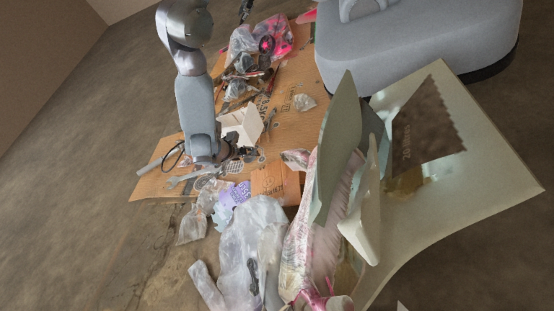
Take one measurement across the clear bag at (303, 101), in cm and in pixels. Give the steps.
Actual size ≈ 9.3 cm
Edge pixels: (293, 104), (314, 99)
Apparent size = √((314 - 293)² + (104 - 99)²) = 22 px
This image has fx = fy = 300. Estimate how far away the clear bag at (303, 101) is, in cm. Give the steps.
Distance = focal length · actual size / apparent size = 300 · 9.3 / 22 = 126.8 cm
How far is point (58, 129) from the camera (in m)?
2.305
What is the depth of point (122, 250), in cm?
119.6
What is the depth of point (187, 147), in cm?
89.2
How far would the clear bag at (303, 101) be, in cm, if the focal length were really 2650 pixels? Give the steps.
Distance = focal length · actual size / apparent size = 2650 · 9.3 / 22 = 1120.2 cm
